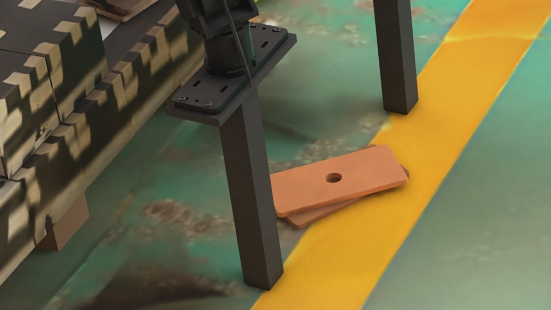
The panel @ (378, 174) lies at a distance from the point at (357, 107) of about 0.22 m.
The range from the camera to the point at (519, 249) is 2.54 m.
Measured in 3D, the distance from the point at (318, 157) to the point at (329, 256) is 0.25 m.
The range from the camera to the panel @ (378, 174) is 2.69 m.
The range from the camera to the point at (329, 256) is 2.58 m.
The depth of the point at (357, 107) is 2.88 m.
